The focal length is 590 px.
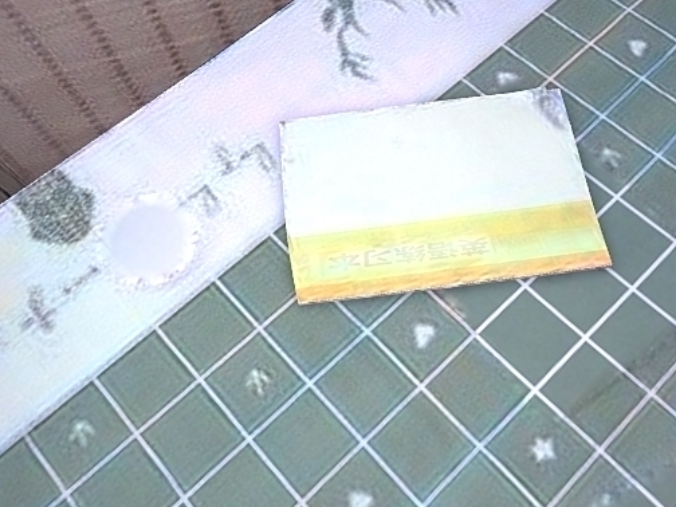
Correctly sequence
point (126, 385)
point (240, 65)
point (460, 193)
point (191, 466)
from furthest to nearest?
point (240, 65), point (460, 193), point (126, 385), point (191, 466)

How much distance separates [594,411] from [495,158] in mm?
182

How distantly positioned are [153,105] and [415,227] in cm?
23.0

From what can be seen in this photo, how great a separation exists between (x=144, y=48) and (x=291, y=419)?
1.698 ft

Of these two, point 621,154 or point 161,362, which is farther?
point 621,154

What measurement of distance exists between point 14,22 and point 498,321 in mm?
592

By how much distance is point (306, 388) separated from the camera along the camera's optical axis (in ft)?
1.195

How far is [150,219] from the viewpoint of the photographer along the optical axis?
0.427 m

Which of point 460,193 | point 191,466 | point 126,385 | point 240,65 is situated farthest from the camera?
point 240,65

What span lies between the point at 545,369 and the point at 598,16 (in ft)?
0.970

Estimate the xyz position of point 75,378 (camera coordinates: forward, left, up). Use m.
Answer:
(0.384, 0.166, -0.080)

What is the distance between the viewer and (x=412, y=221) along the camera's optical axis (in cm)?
39.9

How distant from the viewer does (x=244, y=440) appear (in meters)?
0.355

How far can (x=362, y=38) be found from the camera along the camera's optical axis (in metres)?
0.477

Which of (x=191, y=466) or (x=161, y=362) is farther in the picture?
(x=161, y=362)

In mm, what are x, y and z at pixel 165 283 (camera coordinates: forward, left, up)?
(405, 115, -21)

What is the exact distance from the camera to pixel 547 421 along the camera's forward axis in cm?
33.9

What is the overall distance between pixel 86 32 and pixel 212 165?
0.341m

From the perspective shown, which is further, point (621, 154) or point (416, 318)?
point (621, 154)

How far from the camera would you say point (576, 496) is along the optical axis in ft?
1.052

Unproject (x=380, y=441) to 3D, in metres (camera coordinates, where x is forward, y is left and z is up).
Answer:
(0.346, -0.026, -0.112)

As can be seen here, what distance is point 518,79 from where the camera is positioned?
1.459 feet

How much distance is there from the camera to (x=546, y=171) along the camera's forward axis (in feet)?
1.325
